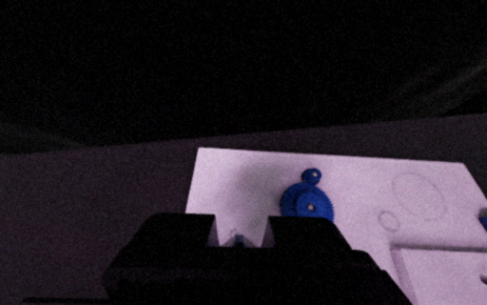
Question: Tell me if the blue small gear at (307, 177) is further right than the fingers. Reply YES or NO.
Answer: YES

Question: How far up or down in the gripper frame must the TCP shift to be aligned with the blue small gear at (307, 177)?
Answer: Up 1.1 in

Question: please estimate depth for the blue small gear at (307, 177)
Answer: About 7.7 in

